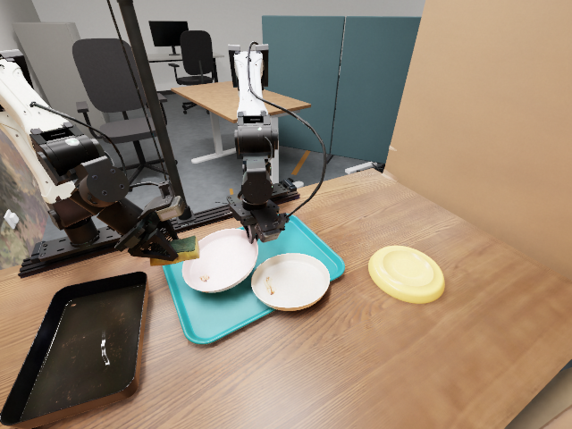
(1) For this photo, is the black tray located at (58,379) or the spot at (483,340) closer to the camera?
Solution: the black tray located at (58,379)
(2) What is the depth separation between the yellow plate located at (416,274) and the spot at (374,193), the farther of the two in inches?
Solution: about 13.8 inches
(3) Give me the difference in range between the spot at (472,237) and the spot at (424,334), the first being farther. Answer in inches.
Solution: about 10.0 inches
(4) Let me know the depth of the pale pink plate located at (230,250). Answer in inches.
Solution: about 26.4 inches
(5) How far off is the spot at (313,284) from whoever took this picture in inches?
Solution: about 25.0 inches
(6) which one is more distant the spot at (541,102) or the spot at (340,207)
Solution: the spot at (340,207)
